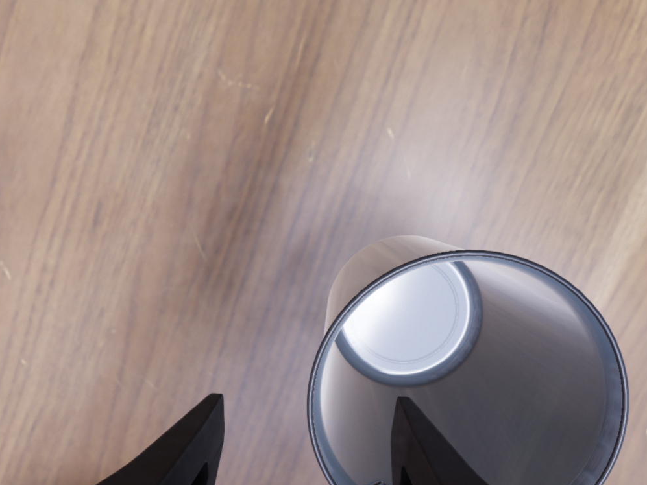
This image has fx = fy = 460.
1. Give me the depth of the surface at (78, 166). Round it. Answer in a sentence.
That's 20 cm.
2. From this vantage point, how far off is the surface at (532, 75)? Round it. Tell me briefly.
19 cm.
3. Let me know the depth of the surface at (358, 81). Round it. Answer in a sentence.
It's roughly 19 cm from the lens.
